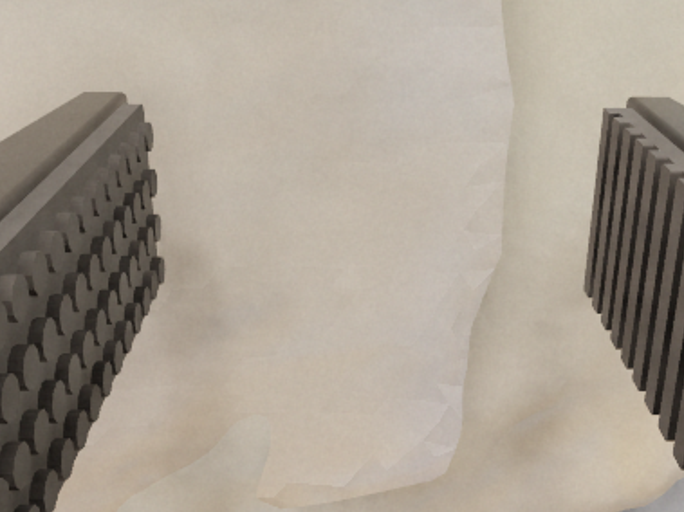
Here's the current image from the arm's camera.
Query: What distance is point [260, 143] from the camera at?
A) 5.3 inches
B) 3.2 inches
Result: A
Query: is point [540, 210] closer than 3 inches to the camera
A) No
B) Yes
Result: A
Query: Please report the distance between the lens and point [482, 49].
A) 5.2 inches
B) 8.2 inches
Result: A
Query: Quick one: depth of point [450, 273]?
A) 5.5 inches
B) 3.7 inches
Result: A
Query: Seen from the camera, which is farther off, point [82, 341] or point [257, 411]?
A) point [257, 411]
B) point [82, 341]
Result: A
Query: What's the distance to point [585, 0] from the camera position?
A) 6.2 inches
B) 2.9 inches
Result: A
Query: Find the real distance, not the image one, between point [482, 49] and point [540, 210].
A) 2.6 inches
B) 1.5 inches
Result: B
